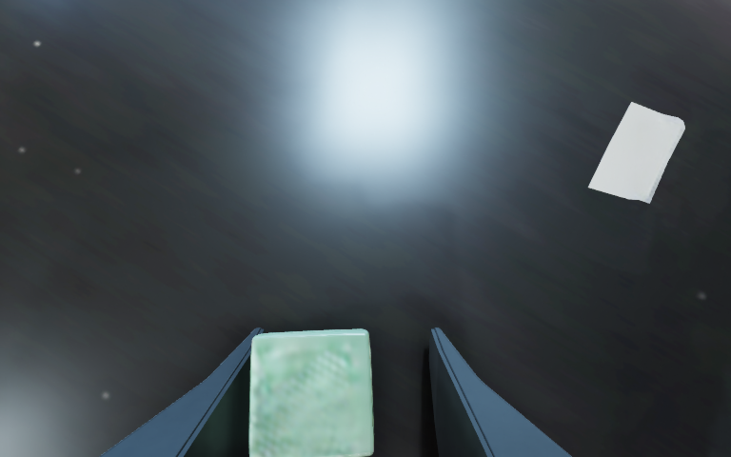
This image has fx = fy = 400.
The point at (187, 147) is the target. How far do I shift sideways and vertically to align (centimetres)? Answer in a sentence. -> Jog 5.7 cm to the left and 6.0 cm up.
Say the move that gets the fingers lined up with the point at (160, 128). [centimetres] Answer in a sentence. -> Move the gripper 6.7 cm to the left and 6.6 cm up.
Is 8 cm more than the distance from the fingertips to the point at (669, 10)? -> no
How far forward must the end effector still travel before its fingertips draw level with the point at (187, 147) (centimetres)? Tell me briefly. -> About 3.1 cm, forward only.
